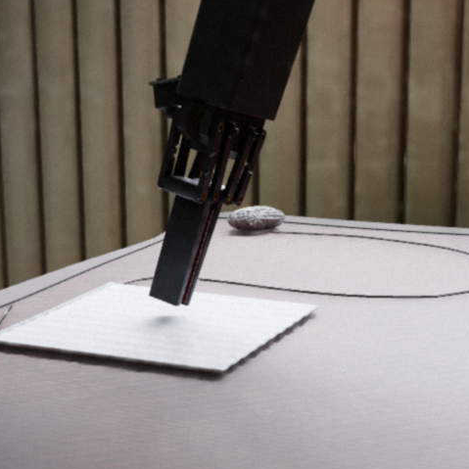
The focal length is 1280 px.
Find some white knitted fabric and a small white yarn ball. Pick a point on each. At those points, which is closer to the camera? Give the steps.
White knitted fabric: at (184, 336), depth: about 84.4 cm
Small white yarn ball: at (254, 222), depth: about 118.5 cm
Depths: 84.4 < 118.5
Closer: white knitted fabric
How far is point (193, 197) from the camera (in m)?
0.840
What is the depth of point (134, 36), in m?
1.468
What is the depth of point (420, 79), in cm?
135.2
